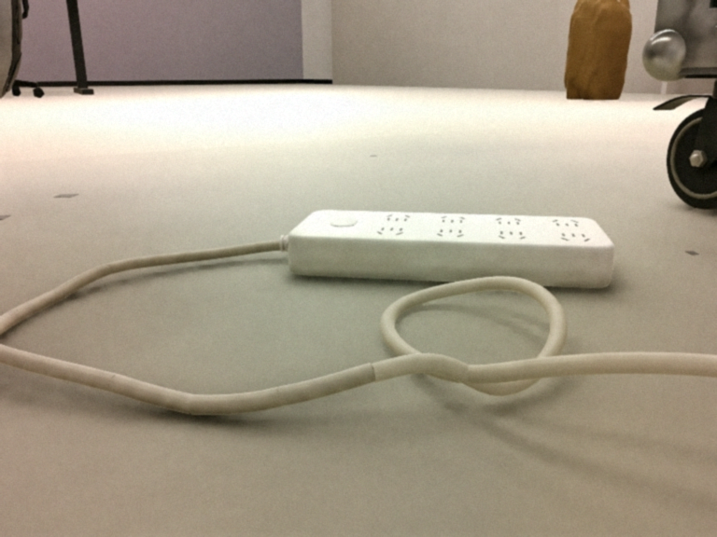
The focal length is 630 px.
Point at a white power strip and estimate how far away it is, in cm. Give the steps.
Position in the image: (361, 254)
Opposite edges: (280, 239), (614, 254)
Span in pixels = √((614 - 280)² + (254 - 239)²) = 334 px
True span ≈ 22.3 cm
Depth = focal length · true span / span in pixels = 630 · 22.3 / 334 = 42.1 cm
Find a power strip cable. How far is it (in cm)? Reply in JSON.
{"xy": [490, 381], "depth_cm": 26.0}
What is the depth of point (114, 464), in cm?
23.3
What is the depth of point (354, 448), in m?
0.243
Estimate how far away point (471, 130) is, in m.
1.568
